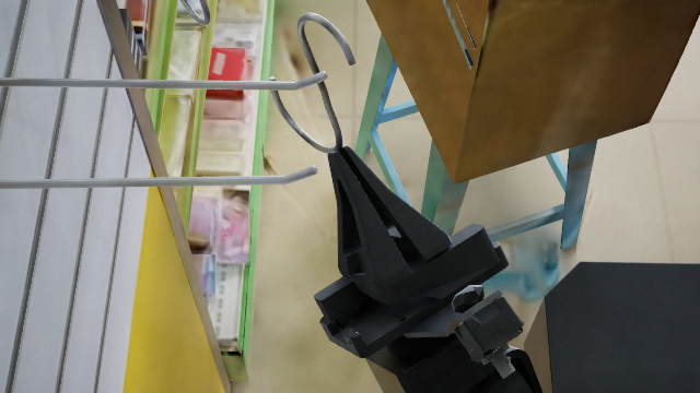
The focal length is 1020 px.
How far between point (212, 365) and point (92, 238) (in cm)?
75.1

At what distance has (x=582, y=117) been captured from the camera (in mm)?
1415

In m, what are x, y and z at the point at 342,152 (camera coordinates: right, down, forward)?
(-0.004, -0.025, 0.573)

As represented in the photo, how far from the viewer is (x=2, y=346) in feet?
2.021

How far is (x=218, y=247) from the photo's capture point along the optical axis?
5.655 ft

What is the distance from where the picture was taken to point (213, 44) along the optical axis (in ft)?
6.368

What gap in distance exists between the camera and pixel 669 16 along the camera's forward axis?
127.3 centimetres

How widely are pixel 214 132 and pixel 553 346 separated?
0.711 metres

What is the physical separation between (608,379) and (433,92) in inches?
20.40

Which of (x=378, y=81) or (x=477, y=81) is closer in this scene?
(x=477, y=81)

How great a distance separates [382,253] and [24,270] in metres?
0.248

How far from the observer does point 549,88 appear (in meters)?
1.314

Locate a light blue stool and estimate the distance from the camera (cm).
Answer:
(580, 180), 171.8 cm

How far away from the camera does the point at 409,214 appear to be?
562mm

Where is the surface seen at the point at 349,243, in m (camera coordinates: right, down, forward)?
(0.000, 0.028, 0.597)

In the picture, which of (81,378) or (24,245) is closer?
(24,245)

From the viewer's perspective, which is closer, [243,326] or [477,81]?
[477,81]

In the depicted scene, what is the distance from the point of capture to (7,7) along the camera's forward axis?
61.5 centimetres
